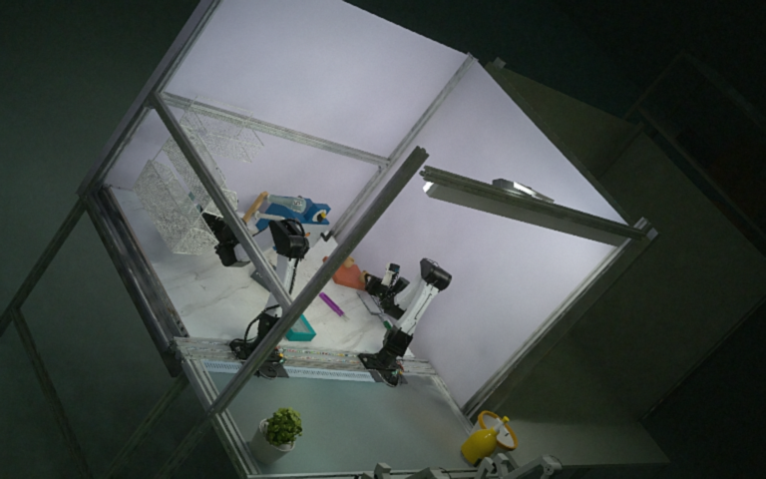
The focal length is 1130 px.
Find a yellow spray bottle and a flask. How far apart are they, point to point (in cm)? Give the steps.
Yellow spray bottle: pixel (484, 440), depth ≈ 388.7 cm
Flask: pixel (298, 207), depth ≈ 392.3 cm
Gap across the image ≈ 103.1 cm
Depth gap = 392.3 − 388.7 = 3.6 cm
Straight-line distance = √(gap across the image² + depth gap²) = √(103.1² + 3.6²) = 103.2 cm
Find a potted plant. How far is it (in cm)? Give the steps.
Location: (279, 438)
Edges: (252, 453), (299, 418)
Apparent span = √((299 − 252)² + (453 − 418)²) = 59 px
True span ≈ 16.7 cm
Depth = focal length × true span / apparent span = 1130 × 16.7 / 59 = 319.8 cm
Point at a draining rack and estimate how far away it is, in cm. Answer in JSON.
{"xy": [252, 212], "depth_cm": 400.0}
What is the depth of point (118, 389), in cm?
429.4
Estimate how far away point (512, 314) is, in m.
4.102
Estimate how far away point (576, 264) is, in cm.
395.8
